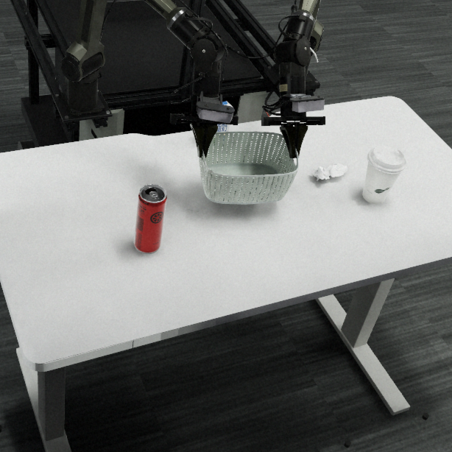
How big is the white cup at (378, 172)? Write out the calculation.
Real span ~ 14.2 cm
Edge pixels: (362, 197), (395, 148)
Apparent span = sqrt((395 - 362)**2 + (197 - 148)**2) = 59 px
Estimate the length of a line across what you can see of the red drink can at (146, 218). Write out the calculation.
Real span ~ 5.7 cm
Edge pixels: (136, 217), (164, 220)
Apparent span = sqrt((164 - 136)**2 + (220 - 217)**2) = 28 px
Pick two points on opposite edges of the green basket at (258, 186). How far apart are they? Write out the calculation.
Real span ~ 21.8 cm
Edge pixels: (200, 167), (298, 167)
Apparent span = 298 - 200 = 98 px
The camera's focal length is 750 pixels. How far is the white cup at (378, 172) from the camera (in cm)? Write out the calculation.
Depth = focal length * real span / apparent span = 750 * 14.2 / 59 = 180.5 cm
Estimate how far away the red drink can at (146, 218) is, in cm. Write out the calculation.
Depth = focal length * real span / apparent span = 750 * 5.7 / 28 = 152.7 cm
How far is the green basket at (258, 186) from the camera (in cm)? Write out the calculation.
Depth = focal length * real span / apparent span = 750 * 21.8 / 98 = 166.8 cm
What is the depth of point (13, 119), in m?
3.053
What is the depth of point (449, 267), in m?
2.761
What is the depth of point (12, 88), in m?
3.213
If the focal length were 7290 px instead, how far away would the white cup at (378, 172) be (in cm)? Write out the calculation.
Depth = focal length * real span / apparent span = 7290 * 14.2 / 59 = 1754.5 cm
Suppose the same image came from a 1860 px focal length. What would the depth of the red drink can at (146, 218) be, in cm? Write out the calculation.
Depth = focal length * real span / apparent span = 1860 * 5.7 / 28 = 378.6 cm
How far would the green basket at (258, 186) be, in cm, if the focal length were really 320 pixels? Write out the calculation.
Depth = focal length * real span / apparent span = 320 * 21.8 / 98 = 71.2 cm
